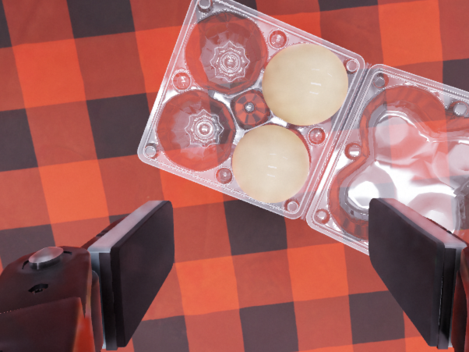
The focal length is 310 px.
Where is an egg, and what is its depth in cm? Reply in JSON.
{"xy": [266, 175], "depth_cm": 14.8}
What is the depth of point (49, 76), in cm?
20.5
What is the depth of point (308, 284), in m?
0.226
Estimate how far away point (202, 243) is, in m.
0.220
